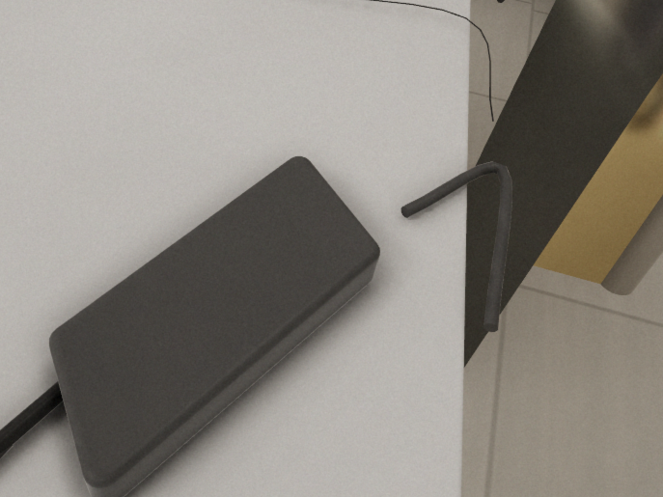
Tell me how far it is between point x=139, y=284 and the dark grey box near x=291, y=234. 0.042m
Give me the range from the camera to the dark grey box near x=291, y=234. 0.178m
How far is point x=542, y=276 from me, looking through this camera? 1.165m
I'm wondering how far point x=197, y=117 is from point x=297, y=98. 0.039m
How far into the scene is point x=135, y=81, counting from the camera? 0.236m
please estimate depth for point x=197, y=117 0.227m
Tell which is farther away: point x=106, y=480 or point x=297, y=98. point x=297, y=98
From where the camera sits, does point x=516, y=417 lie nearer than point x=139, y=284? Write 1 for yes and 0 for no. 0
